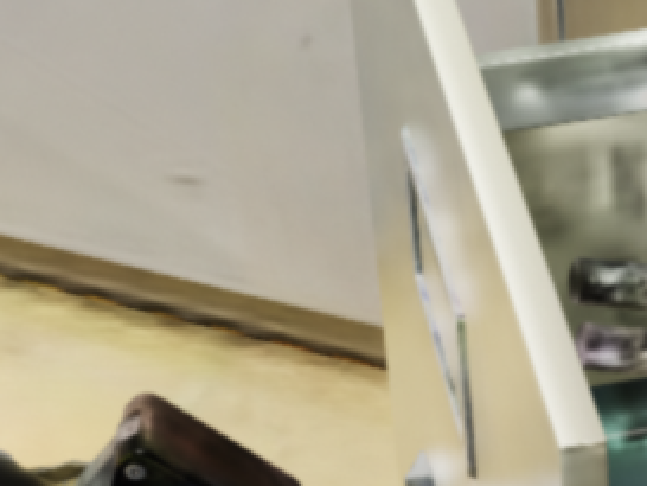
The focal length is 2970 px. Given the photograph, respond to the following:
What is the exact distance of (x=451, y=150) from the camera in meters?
0.720

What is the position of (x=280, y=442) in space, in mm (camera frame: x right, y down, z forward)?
(-18, 86, 1285)

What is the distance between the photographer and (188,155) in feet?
4.140

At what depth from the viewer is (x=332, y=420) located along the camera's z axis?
50.90 inches

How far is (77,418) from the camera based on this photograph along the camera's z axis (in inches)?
51.59

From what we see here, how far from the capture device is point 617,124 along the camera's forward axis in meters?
0.968

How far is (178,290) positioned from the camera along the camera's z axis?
134.9 cm

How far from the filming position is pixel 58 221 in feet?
4.343

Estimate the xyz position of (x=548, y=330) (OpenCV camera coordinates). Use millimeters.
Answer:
(48, 19, 637)

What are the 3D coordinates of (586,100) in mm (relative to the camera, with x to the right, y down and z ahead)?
(85, -46, 960)

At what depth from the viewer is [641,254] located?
1000 mm

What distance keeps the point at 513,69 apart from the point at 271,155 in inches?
11.90

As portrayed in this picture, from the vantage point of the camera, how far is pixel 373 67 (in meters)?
0.899

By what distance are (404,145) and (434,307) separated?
46 millimetres
